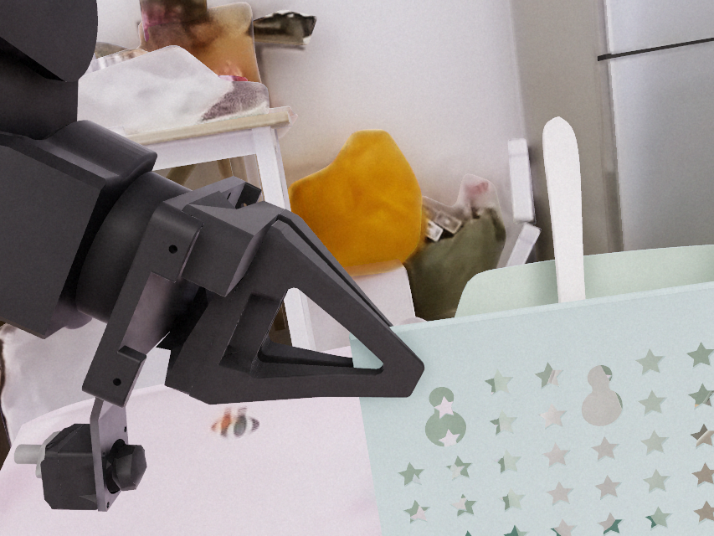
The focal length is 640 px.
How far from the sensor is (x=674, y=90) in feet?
5.930

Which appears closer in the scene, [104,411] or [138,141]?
[104,411]

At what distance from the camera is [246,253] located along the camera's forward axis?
19.3 centimetres

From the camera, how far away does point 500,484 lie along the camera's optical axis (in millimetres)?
252

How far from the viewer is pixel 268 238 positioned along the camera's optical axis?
0.687 feet

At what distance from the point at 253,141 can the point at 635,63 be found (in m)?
1.265

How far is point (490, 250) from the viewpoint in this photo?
87.14 inches

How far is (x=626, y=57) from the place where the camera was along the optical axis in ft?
5.834

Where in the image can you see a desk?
(254, 141)

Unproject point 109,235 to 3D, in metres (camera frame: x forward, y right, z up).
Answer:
(0.208, -0.080, 0.010)

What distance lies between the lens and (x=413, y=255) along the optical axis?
2159 mm

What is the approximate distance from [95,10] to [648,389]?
25.0 cm

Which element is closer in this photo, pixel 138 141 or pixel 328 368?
pixel 328 368

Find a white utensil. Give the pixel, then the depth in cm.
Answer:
[571, 268], 28.7 cm

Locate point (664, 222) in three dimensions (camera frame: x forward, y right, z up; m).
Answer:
(1.884, 0.919, 0.136)

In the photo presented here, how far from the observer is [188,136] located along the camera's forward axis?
0.962 metres

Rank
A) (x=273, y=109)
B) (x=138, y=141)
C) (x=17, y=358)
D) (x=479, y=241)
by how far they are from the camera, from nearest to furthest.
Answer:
(x=138, y=141)
(x=273, y=109)
(x=17, y=358)
(x=479, y=241)

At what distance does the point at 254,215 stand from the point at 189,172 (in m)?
1.764

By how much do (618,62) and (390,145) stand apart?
27.72 inches
